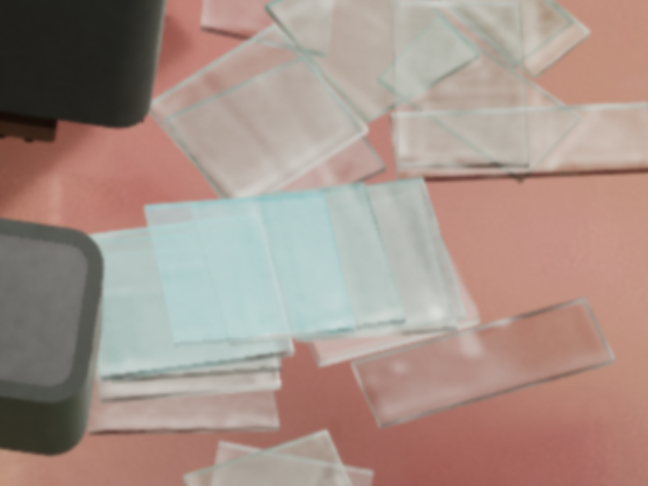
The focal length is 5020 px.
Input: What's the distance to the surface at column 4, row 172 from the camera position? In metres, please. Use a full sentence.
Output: The depth at the surface at column 4, row 172 is 1.61 metres.
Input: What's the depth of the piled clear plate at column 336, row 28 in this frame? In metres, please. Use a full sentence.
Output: The depth of the piled clear plate at column 336, row 28 is 1.63 metres.
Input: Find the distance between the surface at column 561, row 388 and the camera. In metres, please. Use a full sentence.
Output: The camera is separated from the surface at column 561, row 388 by 1.59 metres.
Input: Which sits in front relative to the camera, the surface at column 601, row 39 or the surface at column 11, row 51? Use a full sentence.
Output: The nearer to the camera, of the surface at column 601, row 39 and the surface at column 11, row 51, is the surface at column 11, row 51.
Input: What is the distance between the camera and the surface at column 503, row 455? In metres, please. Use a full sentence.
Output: Looking through the camera, the surface at column 503, row 455 is about 1.58 metres away.
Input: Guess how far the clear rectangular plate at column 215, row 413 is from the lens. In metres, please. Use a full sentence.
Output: The depth at the clear rectangular plate at column 215, row 413 is 1.57 metres.
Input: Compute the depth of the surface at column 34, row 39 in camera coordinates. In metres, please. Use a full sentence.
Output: From the look of it, the surface at column 34, row 39 is 1.42 metres from the camera.
